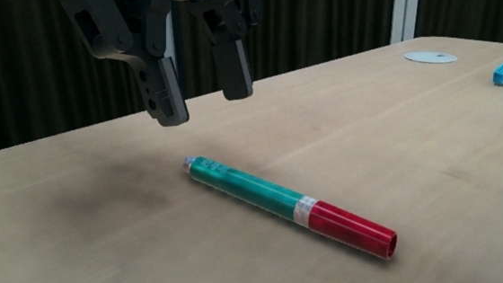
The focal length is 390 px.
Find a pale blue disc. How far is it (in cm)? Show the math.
Pixel: (444, 58)
Edges: (406, 57), (454, 57)
Size in pixels = 454 − 406 = 48 px
Real size ≈ 7.0 cm
Depth = focal length × real size ÷ size in pixels = 390 × 7.0 ÷ 48 = 56.9 cm
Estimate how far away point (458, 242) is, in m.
0.204
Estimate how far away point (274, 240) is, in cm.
20.9
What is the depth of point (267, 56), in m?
0.831
